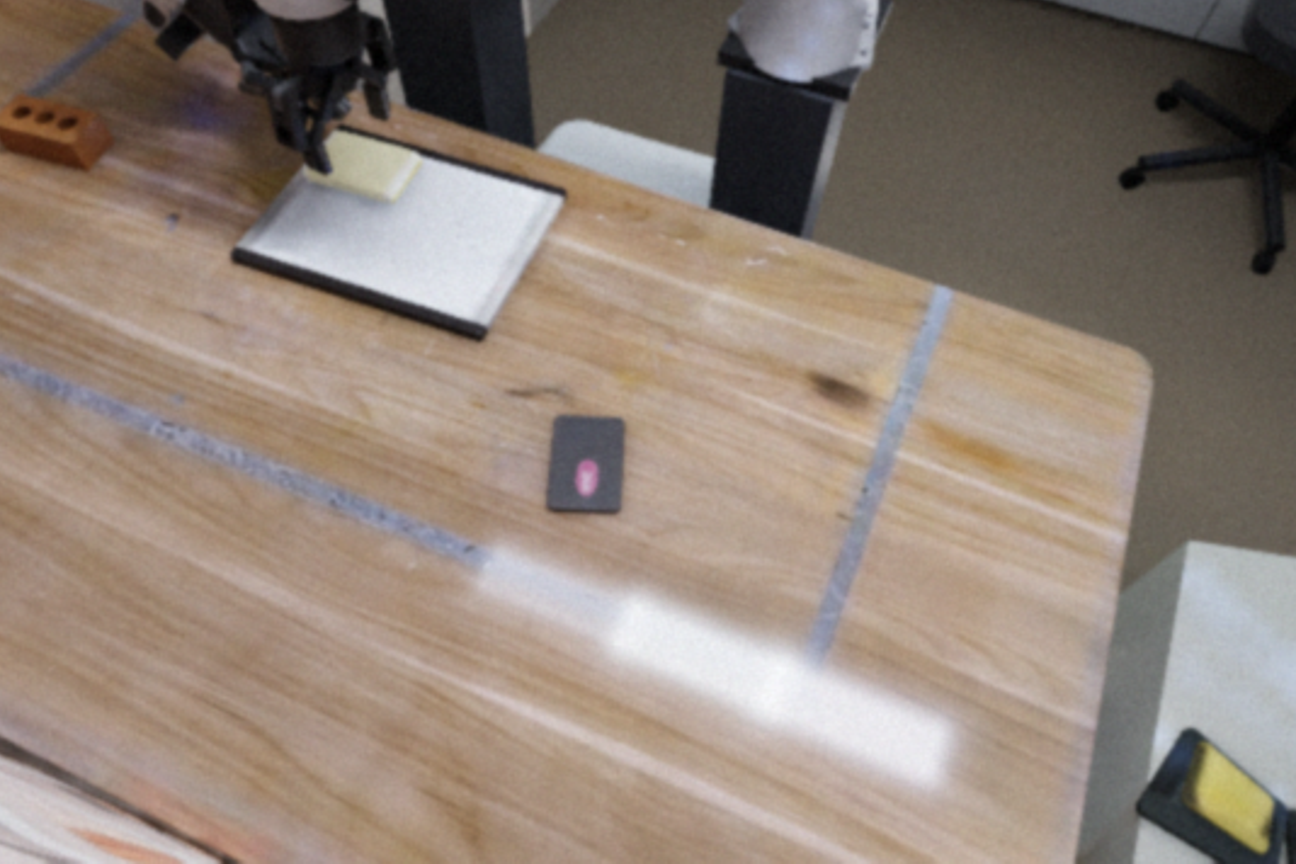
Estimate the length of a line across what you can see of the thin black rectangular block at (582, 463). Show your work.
Actual span ≈ 6.4 cm
Edge pixels: (551, 462), (623, 466)
Apparent span = √((623 - 551)² + (466 - 462)²) = 72 px
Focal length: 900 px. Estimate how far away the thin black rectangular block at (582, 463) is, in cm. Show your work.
Distance from the camera = focal length × actual span / apparent span = 900 × 6.4 / 72 = 80.0 cm
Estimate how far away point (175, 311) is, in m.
0.88
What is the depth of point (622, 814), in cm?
65.2
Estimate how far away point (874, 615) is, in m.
0.74
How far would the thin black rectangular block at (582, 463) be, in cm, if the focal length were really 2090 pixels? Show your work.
Distance from the camera = focal length × actual span / apparent span = 2090 × 6.4 / 72 = 185.8 cm
